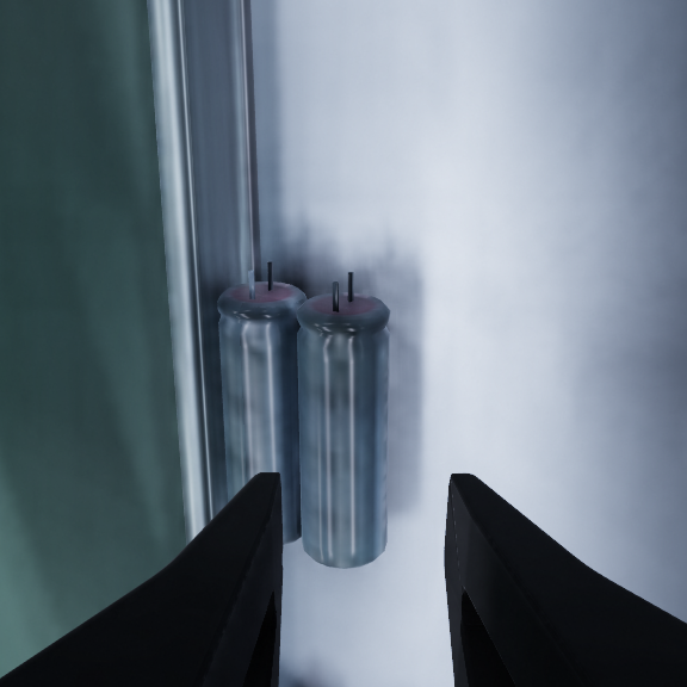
Less than 30 centimeters between the lens and the capacitor at pixel (327, 371)? Answer yes or no.
=> yes
What's the z-distance of pixel (191, 211) from the camera? (Unit: centimeters) Round it.
=> 13
What's the z-distance of pixel (466, 676) from the camera? (Unit: centimeters) Round it.
=> 10
Looking at this photo, what's the depth of pixel (0, 12)? (Unit: centimeters) Round it.
=> 15
Is pixel (208, 506) further away from the camera than pixel (36, 575)? Answer yes or no.
=> no
